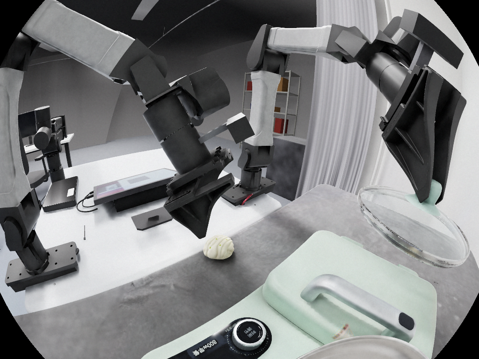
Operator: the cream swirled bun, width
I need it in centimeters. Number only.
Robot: 5.5
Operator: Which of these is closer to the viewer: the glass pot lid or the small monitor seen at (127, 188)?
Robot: glass pot lid
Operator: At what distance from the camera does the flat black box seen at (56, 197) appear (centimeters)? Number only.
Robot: 35.4
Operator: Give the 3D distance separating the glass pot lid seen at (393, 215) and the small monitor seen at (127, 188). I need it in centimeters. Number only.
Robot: 51.0
